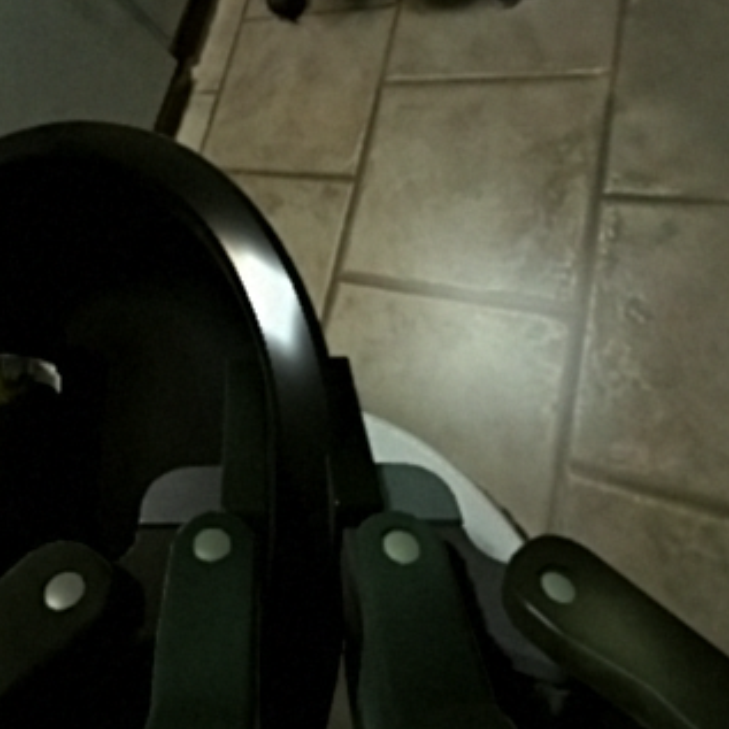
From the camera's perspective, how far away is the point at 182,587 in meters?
0.080

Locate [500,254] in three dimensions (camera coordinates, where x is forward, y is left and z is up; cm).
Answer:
(79.2, -15.3, 15.1)

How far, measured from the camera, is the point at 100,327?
0.186m

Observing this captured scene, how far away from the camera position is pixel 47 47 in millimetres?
708

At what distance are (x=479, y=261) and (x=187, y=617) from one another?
29.81 inches

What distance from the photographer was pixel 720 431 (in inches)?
27.86

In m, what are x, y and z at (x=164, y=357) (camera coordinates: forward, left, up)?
(0.177, 0.061, 0.004)

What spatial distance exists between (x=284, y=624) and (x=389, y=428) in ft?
2.068

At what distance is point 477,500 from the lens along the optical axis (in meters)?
0.694

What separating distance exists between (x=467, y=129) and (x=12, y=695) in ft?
2.804

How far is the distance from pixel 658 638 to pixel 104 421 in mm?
144

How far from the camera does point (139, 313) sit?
0.182 m

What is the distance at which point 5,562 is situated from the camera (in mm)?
150

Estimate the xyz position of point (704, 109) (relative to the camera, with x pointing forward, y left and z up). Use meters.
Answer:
(0.737, -0.374, 0.305)

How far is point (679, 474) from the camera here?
2.346 ft

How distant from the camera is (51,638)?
0.073m

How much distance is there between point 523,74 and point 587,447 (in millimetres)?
468
